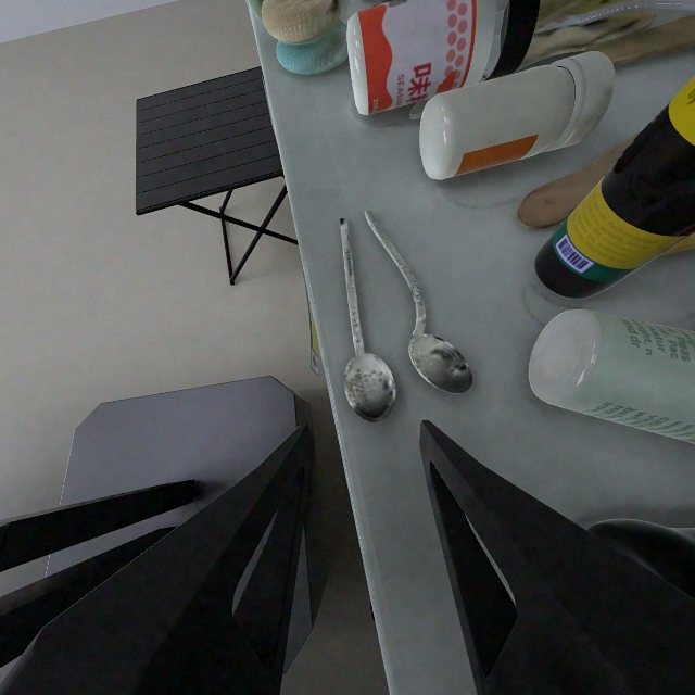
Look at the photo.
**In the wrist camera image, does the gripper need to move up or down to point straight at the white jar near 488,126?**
up

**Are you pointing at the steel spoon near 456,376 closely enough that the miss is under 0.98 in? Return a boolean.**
false

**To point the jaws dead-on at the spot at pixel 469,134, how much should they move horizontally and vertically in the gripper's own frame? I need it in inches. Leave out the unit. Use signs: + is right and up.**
(2.9, 5.2)

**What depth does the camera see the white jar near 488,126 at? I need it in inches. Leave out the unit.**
7.1

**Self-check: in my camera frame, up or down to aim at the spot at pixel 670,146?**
up

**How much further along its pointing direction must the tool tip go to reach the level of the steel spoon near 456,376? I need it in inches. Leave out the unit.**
2.3

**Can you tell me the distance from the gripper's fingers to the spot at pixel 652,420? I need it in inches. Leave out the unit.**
5.3

